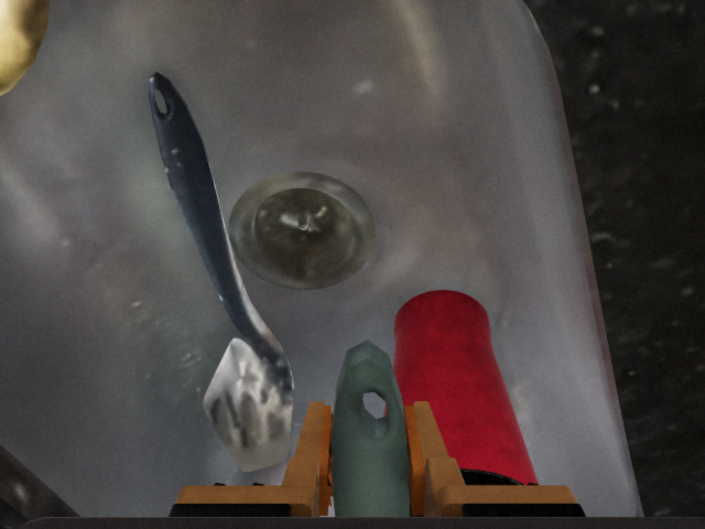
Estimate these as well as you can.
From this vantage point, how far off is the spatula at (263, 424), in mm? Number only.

460

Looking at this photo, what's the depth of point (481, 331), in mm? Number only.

420

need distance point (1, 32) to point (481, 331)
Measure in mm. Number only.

331

